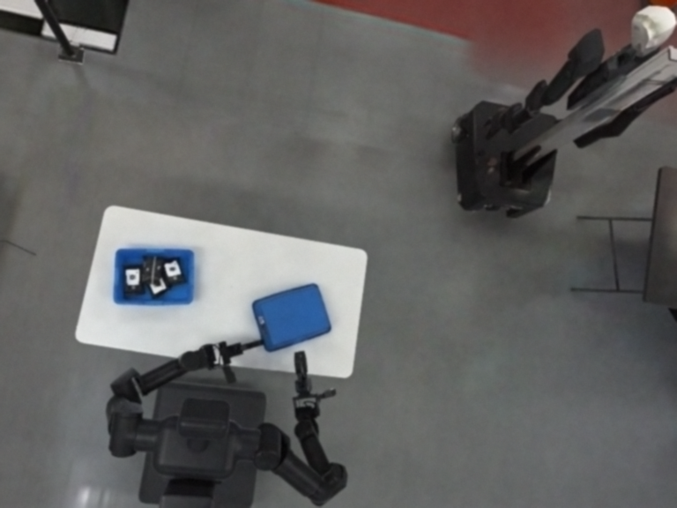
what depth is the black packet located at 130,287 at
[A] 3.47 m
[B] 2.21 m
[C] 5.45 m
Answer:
[B] 2.21 m
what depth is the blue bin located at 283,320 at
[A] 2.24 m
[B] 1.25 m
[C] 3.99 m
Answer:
[A] 2.24 m
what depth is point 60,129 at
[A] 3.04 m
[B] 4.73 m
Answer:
[A] 3.04 m
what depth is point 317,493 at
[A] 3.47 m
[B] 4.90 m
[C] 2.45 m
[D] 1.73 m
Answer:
[D] 1.73 m
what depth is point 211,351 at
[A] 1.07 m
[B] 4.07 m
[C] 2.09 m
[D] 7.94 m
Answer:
[C] 2.09 m
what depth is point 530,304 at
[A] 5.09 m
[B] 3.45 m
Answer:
[B] 3.45 m
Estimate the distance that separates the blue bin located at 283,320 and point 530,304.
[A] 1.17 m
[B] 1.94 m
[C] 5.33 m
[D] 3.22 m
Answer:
[B] 1.94 m
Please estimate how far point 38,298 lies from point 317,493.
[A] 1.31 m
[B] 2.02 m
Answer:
[B] 2.02 m
